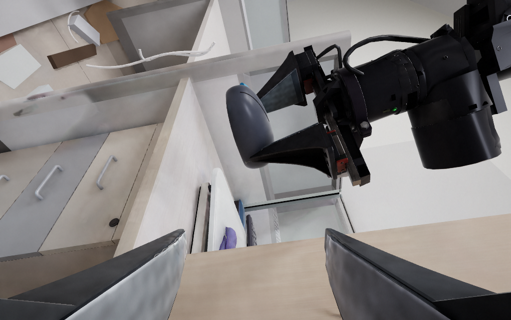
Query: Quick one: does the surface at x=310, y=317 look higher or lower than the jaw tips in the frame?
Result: lower
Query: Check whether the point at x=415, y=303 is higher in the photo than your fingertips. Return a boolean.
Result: false
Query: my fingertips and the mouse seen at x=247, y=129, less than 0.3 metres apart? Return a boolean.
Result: true
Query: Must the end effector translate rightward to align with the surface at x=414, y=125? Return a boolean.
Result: true
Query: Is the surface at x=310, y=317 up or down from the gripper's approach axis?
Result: down
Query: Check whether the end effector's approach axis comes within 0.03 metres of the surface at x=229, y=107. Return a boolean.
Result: false
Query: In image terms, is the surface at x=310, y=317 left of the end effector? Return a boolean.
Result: false
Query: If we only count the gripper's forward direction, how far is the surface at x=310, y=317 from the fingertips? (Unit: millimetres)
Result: 121
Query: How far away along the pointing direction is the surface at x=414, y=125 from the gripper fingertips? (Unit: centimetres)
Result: 15.3
